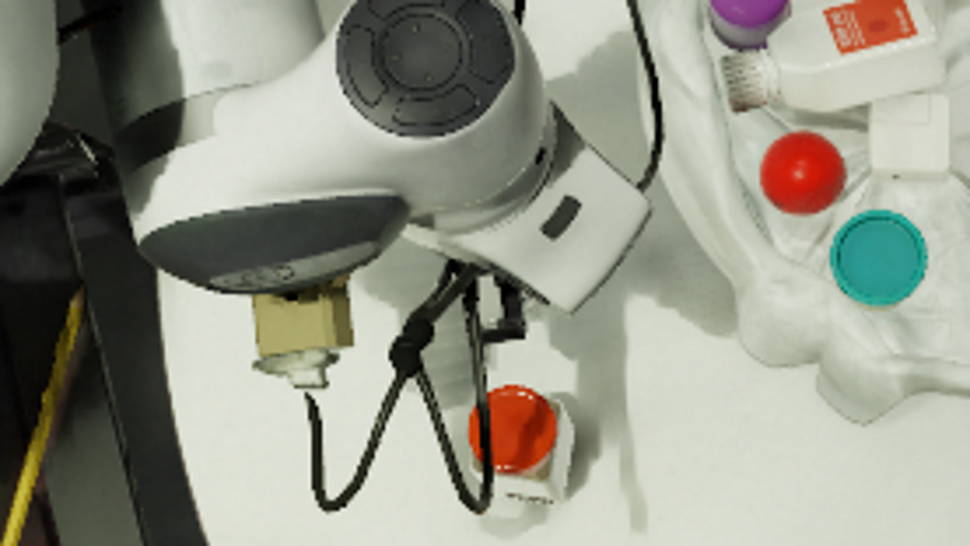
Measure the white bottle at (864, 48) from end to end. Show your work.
True size ≈ 9.3 cm
Edge pixels: (764, 74), (934, 31)
Apparent size = √((934 − 764)² + (74 − 31)²) = 175 px
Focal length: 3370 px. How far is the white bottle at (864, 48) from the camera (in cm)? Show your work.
Distance = focal length × true size ÷ apparent size = 3370 × 9.3 ÷ 175 = 179.1 cm
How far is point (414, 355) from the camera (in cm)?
141.8
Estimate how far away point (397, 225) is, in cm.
139.5
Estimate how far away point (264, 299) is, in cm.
149.3
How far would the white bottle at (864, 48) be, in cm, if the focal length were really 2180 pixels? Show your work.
Distance = focal length × true size ÷ apparent size = 2180 × 9.3 ÷ 175 = 115.9 cm
